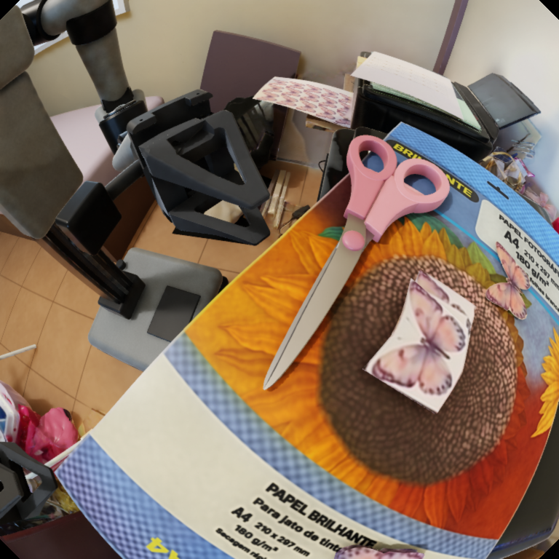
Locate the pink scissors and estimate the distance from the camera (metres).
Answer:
[399,193], 0.148 metres

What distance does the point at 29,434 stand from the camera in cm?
58.5

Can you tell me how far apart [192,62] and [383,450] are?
65.33 inches

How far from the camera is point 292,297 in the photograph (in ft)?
0.42

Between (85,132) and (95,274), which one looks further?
(85,132)

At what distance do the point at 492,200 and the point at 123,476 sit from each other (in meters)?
0.32

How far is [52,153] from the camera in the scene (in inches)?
12.04

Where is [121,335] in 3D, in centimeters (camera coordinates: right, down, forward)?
(-59.4, 21.3, 85.3)

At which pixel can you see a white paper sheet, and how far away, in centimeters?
(375,67), 38.8 centimeters

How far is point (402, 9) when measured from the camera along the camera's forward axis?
0.60 meters

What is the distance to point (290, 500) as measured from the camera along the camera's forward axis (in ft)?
0.28

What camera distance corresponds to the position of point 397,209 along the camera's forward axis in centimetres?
14.2

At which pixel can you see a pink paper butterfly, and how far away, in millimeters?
[507,295], 127 millimeters

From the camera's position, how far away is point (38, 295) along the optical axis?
3.656 feet

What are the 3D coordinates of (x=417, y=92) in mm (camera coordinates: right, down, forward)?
(248, -337, 342)

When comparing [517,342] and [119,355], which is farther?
[119,355]

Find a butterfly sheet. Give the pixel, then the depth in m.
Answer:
(318, 97), 0.515 m

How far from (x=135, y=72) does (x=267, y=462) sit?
1.88 meters

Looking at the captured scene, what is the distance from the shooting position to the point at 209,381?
10.9 centimetres

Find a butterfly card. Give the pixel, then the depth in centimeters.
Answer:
[466,311], 12.2 centimeters

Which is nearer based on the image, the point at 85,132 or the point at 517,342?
the point at 517,342

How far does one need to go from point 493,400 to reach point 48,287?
71.61 inches
